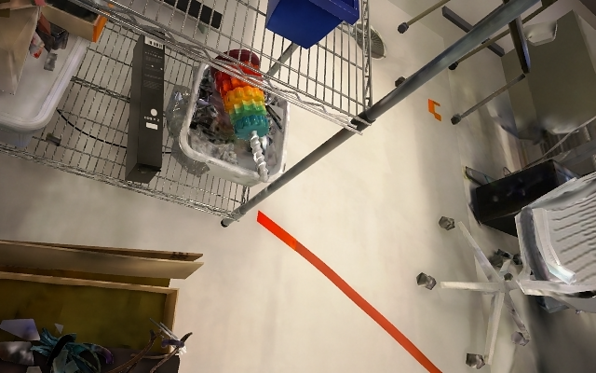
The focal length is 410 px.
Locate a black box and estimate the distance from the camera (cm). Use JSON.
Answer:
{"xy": [141, 155], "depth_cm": 103.3}

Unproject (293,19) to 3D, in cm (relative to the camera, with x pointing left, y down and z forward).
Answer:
(0.8, -30.1, 73.9)

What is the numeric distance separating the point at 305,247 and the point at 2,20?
1092 mm

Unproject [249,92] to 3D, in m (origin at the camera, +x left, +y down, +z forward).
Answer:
(0.137, -0.263, 1.154)

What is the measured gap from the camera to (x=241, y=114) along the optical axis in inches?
45.63

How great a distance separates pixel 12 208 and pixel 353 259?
3.730 ft

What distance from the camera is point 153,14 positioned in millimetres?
1540

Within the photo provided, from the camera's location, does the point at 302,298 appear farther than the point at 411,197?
No

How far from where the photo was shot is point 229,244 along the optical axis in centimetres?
135.9

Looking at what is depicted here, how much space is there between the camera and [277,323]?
134.8 cm

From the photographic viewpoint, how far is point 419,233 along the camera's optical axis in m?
1.91

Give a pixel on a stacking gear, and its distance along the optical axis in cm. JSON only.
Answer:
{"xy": [246, 121], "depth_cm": 113.2}

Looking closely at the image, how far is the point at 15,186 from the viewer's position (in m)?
1.08

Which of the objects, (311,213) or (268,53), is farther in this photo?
(268,53)

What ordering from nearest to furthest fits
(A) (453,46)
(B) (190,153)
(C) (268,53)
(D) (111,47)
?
(A) (453,46) < (B) (190,153) < (D) (111,47) < (C) (268,53)

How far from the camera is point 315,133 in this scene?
5.827 feet

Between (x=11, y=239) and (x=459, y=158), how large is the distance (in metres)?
2.12

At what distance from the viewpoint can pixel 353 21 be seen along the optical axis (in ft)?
2.35

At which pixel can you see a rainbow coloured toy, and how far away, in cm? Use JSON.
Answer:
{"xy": [255, 144], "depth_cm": 115.0}

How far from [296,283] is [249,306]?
20.4 cm
